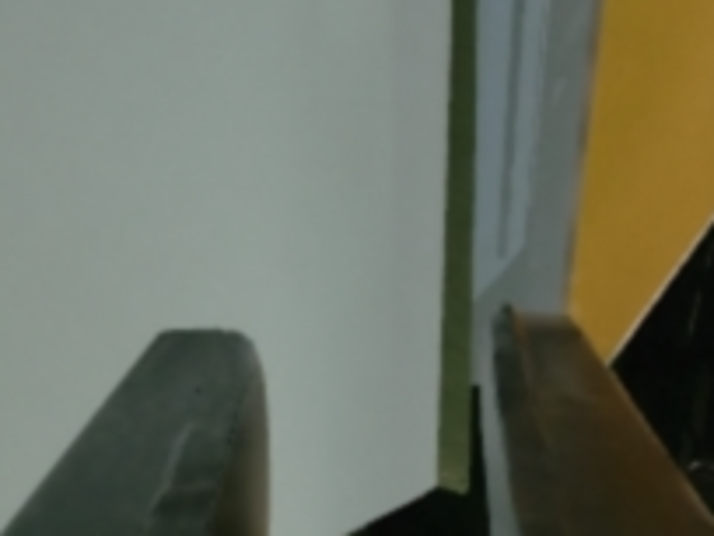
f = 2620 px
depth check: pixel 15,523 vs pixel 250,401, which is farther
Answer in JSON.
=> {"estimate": "pixel 250,401"}
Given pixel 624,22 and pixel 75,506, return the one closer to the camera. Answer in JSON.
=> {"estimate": "pixel 75,506"}
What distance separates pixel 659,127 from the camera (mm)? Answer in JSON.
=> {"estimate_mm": 181}
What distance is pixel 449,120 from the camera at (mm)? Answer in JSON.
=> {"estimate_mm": 166}
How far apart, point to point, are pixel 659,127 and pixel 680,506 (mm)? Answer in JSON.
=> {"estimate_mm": 72}
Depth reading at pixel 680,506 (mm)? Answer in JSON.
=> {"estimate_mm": 112}
